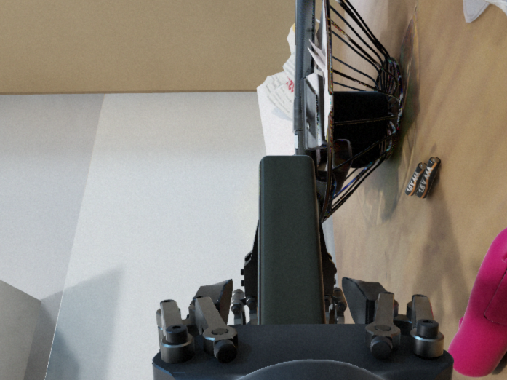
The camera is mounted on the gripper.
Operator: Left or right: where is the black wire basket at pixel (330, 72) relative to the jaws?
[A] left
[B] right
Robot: [B] right
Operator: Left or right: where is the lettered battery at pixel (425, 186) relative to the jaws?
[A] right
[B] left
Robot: [A] right
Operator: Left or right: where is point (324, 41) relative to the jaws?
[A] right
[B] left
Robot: [A] right
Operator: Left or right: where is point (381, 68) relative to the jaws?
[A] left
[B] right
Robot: [B] right
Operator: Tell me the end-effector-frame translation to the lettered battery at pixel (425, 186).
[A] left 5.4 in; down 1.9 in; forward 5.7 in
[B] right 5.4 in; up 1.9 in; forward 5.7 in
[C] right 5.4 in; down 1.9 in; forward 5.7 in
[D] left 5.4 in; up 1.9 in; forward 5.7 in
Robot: [B] right 5.4 in; up 1.9 in; forward 5.7 in
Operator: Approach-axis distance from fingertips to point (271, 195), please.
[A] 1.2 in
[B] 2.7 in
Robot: [B] 2.7 in
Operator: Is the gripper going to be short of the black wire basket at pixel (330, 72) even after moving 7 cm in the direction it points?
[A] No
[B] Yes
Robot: [B] Yes
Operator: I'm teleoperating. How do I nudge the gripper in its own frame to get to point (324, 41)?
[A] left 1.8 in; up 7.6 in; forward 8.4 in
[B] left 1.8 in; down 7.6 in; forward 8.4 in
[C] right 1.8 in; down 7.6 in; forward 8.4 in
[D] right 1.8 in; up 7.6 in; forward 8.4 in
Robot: [D] right 1.8 in; up 7.6 in; forward 8.4 in
